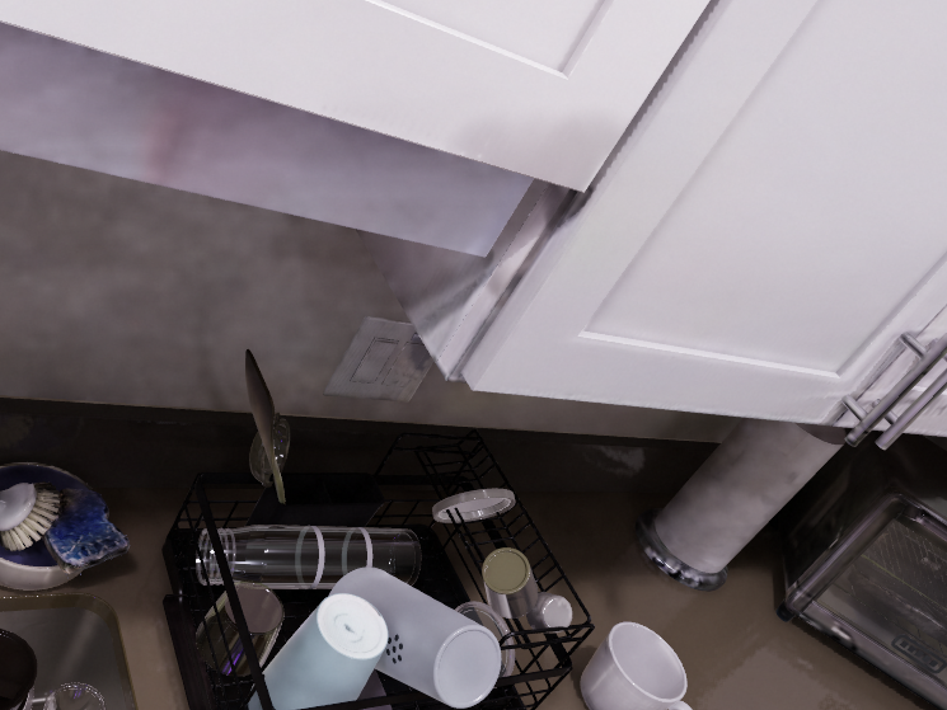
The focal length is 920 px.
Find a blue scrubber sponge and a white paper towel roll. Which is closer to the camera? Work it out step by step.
Blue scrubber sponge: at (76, 540), depth: about 84.0 cm
White paper towel roll: at (753, 454), depth: about 126.1 cm
Compare the depths: 84.0 < 126.1
Closer: blue scrubber sponge
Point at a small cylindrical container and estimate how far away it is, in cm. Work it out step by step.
Position in the image: (500, 572)
Endpoints: (485, 590), (532, 575)
Span in pixels = sqrt((532 - 485)^2 + (590 - 575)^2) = 49 px
Real span: about 4.4 cm
Distance from the camera = focal length * real span / span in pixels = 920 * 4.4 / 49 = 82.6 cm
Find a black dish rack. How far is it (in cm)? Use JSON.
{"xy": [502, 703], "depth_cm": 100.8}
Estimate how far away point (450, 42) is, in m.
0.427
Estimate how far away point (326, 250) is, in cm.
91.5
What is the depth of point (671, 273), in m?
0.623
